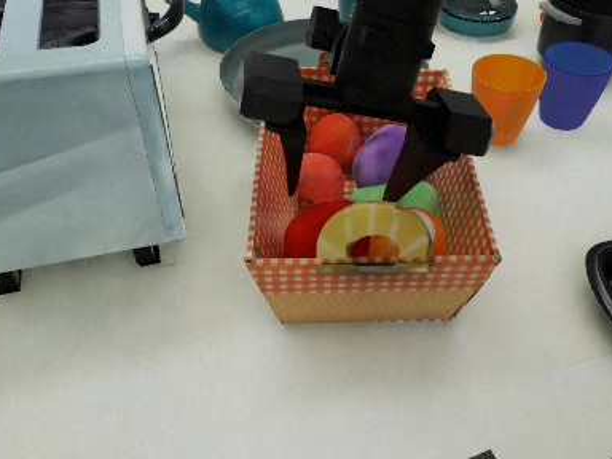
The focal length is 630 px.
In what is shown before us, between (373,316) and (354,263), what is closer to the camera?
(354,263)

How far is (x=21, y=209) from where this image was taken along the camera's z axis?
49.1 cm

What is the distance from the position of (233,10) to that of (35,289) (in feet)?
1.451

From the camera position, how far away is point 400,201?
0.531 m

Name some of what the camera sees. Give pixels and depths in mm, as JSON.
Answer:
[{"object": "blue cup", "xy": [590, 70], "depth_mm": 710}]

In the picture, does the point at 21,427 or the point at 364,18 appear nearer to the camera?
the point at 364,18

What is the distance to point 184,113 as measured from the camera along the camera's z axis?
2.450 feet

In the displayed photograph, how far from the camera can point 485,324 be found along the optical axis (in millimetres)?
518

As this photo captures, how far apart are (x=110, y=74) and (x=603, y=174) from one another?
504mm

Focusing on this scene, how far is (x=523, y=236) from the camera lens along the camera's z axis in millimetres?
591

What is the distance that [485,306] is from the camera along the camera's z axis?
0.531m

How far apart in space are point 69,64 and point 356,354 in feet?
0.973

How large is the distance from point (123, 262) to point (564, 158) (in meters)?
0.472

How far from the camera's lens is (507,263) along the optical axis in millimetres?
566

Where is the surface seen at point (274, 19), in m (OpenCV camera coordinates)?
(-0.041, -0.278, 0.840)

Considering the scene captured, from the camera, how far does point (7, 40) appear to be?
49.3 cm

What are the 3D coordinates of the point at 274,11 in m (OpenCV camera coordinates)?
(-0.041, -0.289, 0.839)

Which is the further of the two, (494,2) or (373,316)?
(494,2)
